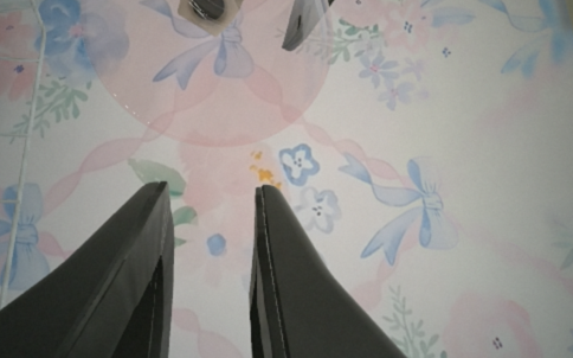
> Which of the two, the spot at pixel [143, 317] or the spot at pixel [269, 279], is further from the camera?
the spot at pixel [143, 317]
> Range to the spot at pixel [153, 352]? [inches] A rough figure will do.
3 inches
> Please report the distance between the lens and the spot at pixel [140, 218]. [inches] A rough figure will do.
3 inches
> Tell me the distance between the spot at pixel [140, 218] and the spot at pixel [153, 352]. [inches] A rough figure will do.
1 inch
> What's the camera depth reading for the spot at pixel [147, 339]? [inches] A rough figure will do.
3 inches
